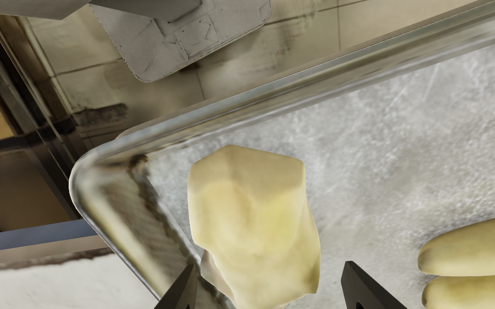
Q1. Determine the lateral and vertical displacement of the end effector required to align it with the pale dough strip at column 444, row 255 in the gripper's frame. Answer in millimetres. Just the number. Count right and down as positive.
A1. (109, 23)

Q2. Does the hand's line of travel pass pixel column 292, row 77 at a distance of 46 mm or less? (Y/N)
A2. N

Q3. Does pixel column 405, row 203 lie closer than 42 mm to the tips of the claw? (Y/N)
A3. N

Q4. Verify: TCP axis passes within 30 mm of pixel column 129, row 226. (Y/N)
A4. N

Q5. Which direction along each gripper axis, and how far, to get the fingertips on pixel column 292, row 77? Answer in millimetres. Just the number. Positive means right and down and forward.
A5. (7, -81, 21)

